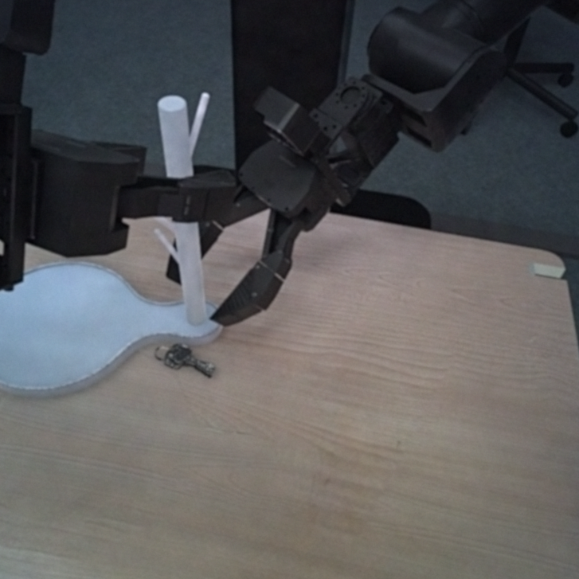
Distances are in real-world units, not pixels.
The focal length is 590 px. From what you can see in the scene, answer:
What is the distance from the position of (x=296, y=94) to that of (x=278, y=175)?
11.71 inches

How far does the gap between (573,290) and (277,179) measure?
1244mm

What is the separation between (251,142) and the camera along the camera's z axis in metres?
0.891

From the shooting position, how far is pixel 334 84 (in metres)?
0.802

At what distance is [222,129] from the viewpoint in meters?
1.976

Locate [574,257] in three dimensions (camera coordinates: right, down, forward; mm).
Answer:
(788, -88, 1623)

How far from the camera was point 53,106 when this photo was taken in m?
2.022

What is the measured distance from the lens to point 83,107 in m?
2.027

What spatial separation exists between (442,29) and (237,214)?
10.53 inches

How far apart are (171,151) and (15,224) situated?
17.2 cm

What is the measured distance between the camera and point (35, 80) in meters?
2.133

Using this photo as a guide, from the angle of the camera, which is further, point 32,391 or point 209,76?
point 209,76

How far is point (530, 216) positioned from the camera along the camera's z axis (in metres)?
1.746

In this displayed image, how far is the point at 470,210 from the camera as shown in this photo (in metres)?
1.749

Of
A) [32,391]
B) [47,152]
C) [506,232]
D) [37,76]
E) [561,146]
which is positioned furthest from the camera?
[37,76]

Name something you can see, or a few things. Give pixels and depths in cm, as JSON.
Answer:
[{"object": "white stand", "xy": [23, 337], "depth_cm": 59.5}]

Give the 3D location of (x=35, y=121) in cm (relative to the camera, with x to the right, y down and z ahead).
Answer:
(-84.7, -56.0, 195.5)

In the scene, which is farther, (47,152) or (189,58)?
(189,58)
